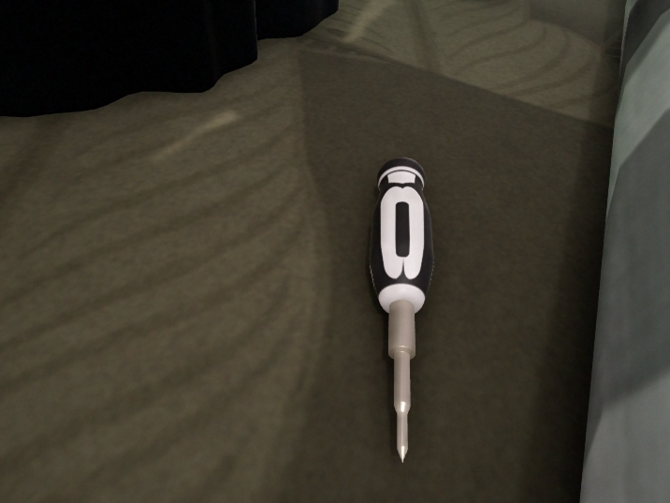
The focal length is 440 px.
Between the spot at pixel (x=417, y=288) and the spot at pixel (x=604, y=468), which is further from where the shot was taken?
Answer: The spot at pixel (x=417, y=288).
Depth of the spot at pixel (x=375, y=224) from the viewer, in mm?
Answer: About 142 millimeters.
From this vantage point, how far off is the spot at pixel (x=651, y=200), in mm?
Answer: About 117 millimeters.
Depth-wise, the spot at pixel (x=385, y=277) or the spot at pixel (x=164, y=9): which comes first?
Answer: The spot at pixel (x=385, y=277).
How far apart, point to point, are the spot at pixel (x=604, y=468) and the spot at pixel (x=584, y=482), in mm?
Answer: About 23 millimeters.
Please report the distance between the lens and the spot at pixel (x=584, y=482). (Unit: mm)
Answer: About 100 millimeters.
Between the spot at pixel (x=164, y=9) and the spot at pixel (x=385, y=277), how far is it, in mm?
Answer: About 153 millimeters.
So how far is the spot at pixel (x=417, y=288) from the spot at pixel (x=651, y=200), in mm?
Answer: About 66 millimeters.
